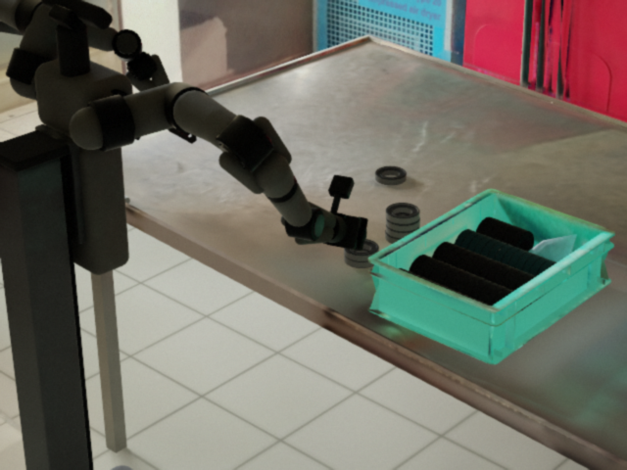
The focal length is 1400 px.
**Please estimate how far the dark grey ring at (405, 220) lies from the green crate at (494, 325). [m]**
around 0.51 m

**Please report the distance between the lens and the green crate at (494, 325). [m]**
around 2.56 m

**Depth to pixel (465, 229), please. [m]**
around 2.92 m

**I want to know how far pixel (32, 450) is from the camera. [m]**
around 2.97 m

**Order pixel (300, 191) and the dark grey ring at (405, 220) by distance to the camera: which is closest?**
pixel (300, 191)

